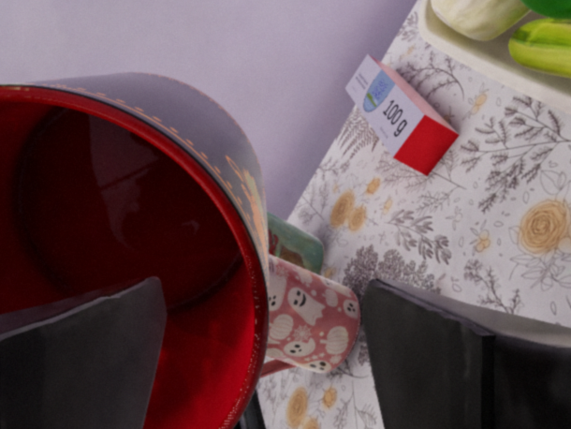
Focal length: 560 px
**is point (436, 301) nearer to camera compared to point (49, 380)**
No

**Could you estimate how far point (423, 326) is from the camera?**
It's roughly 83mm from the lens.

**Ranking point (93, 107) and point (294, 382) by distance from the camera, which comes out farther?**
It's point (294, 382).

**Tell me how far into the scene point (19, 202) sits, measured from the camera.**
220mm, roughly.

